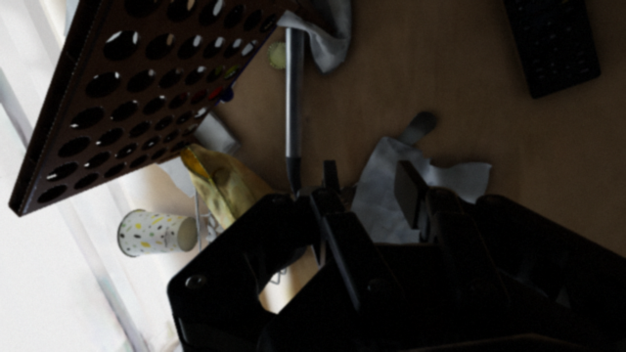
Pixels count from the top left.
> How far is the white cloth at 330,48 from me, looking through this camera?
~346 millimetres
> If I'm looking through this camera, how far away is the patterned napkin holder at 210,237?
~504 millimetres
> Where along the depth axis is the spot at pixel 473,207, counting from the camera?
~126 millimetres
